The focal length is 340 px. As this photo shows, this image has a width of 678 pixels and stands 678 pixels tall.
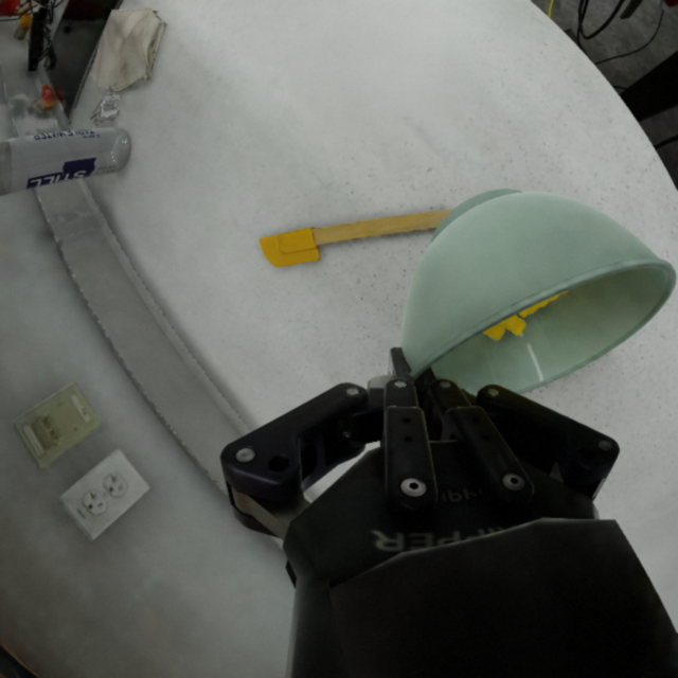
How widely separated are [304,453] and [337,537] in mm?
48

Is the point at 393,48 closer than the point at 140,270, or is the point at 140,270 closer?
the point at 393,48

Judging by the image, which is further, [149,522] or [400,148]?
[149,522]

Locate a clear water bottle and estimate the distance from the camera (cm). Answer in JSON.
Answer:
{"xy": [27, 167], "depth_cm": 25.6}

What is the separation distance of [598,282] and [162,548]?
54.0 cm

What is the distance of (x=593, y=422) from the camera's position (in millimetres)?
276

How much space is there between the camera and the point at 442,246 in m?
0.145

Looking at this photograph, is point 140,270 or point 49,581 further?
point 140,270

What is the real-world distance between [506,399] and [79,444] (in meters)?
0.475

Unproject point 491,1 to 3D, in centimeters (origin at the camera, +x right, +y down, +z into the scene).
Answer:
(12.6, -28.0, 16.5)

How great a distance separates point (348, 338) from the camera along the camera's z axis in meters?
0.366

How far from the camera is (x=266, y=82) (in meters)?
0.279

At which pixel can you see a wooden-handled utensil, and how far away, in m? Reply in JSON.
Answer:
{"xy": [303, 249], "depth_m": 0.335}

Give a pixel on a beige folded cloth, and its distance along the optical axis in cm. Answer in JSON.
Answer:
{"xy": [111, 72], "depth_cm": 32.5}

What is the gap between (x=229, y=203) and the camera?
36.0 centimetres

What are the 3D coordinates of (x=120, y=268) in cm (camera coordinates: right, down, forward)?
(-36.4, -11.7, 48.4)

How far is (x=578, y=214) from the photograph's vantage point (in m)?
0.108

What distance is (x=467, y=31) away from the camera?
0.188 meters

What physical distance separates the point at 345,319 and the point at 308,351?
0.220ft

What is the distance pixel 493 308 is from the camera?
107 millimetres
